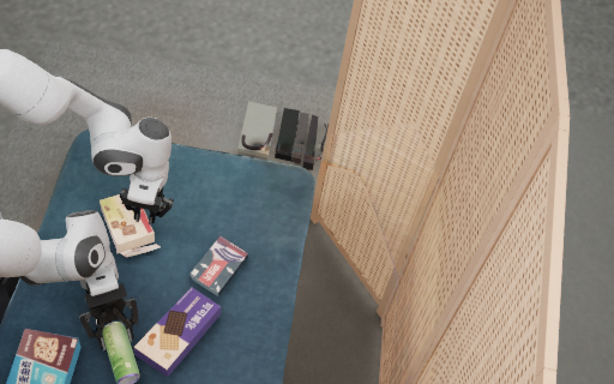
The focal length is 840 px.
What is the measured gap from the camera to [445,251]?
6.854 feet

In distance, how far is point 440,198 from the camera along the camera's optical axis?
7.457ft

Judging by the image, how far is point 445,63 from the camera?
210.3 centimetres

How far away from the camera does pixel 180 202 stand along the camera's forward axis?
235.7cm

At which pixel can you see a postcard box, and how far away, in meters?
(216, 257), 2.239 meters

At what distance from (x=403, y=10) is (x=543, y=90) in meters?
0.790

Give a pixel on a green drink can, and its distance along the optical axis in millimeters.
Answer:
[114, 331], 2014 millimeters

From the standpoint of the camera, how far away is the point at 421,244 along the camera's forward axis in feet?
8.070

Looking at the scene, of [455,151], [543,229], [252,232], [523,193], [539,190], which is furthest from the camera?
[252,232]

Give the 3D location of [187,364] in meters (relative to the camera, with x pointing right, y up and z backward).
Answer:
(-0.295, -0.425, -2.081)

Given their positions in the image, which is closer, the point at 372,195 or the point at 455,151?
the point at 455,151

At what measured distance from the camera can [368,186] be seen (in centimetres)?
272.5

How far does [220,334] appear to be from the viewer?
2137 millimetres

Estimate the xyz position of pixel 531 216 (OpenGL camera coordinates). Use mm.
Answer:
(364, -40, -1364)

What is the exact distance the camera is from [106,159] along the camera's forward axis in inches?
74.06

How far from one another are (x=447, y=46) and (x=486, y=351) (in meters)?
0.883

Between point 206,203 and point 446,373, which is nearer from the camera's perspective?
point 446,373

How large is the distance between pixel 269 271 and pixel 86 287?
1.704ft

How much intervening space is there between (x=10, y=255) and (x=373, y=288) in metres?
1.649
